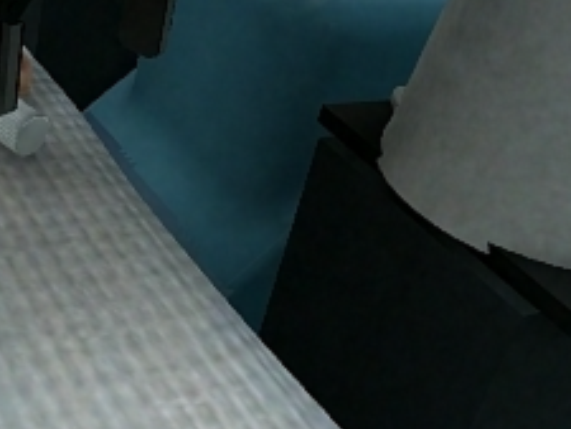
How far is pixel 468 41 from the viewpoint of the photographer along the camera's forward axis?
387mm

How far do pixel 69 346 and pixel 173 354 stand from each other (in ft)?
0.107

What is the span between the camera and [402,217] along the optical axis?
1.349 ft

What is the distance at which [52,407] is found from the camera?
258 millimetres

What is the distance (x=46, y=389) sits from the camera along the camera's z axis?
26.3 cm

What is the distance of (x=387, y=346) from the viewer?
430 millimetres

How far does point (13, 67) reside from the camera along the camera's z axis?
1.034ft

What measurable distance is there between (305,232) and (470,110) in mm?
121

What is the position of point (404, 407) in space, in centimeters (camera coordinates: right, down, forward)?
(5.4, 8.8, 42.6)

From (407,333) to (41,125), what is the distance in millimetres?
186

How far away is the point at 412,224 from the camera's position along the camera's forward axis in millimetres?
407

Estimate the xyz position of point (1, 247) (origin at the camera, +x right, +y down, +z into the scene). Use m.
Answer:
(-0.099, 0.011, 0.311)

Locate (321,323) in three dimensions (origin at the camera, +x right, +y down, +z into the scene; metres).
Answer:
(0.017, 0.055, 0.469)

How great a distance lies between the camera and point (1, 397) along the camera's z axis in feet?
0.839

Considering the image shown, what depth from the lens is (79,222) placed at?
0.336 metres
